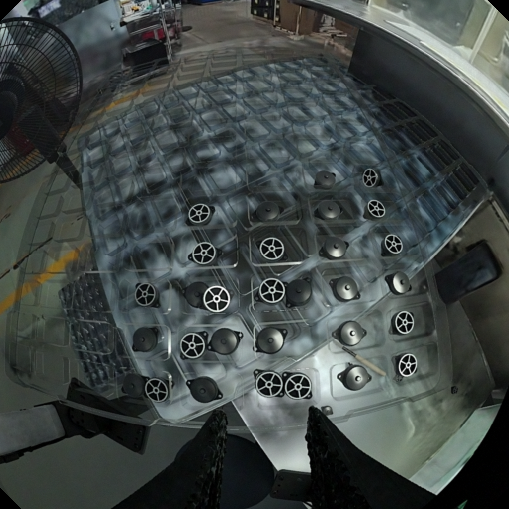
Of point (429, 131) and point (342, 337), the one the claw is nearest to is point (342, 337).
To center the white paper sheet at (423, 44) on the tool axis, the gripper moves 19.5 cm to the right and 29.6 cm up.
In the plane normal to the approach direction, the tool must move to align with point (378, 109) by 18.9 cm to the right and 24.1 cm up.
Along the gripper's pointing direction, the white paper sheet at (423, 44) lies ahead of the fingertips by 14.0 cm.
